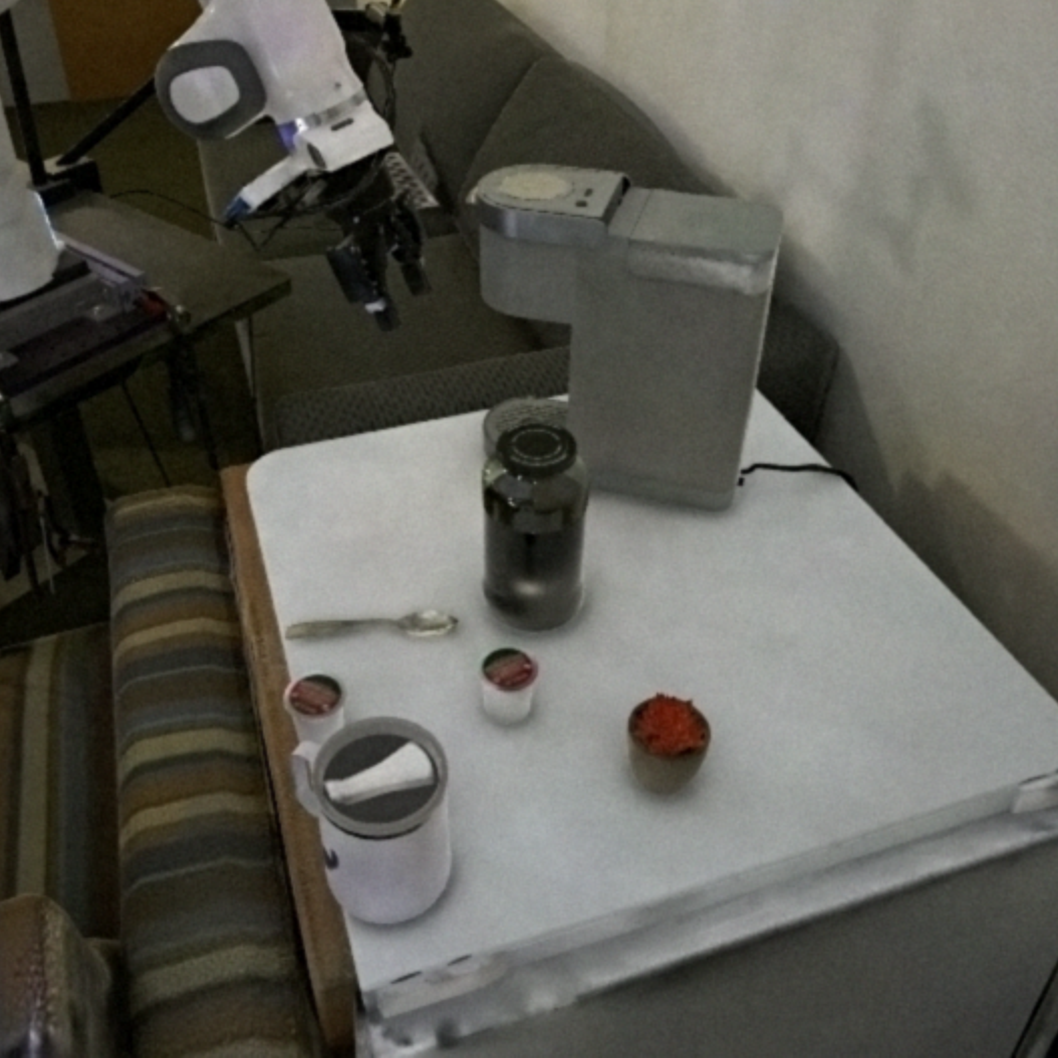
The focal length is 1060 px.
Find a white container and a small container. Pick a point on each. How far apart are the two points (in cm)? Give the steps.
White container: at (370, 884), depth: about 70.5 cm
Small container: at (675, 759), depth: about 77.1 cm
Gap in the image plane: about 22.4 cm
Depth gap = 77.1 - 70.5 = 6.6 cm
Straight-line distance = sqrt(gap in the image plane^2 + depth gap^2) = sqrt(22.4^2 + 6.6^2) = 23.4 cm
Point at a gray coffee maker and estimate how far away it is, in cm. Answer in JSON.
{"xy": [655, 388], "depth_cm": 100.9}
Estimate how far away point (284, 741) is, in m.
0.905
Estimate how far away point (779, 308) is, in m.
1.502
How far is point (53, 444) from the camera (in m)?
1.750
